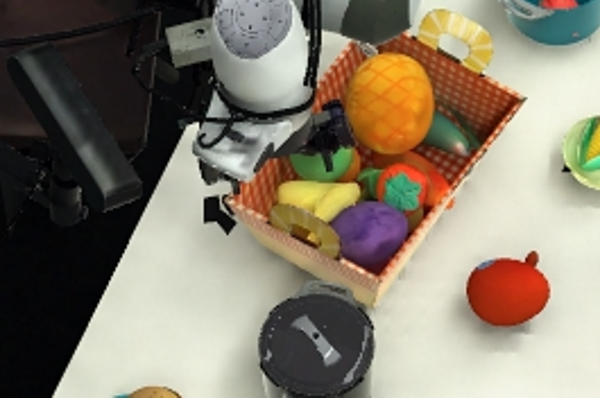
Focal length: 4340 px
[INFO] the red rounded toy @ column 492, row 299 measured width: 8cm
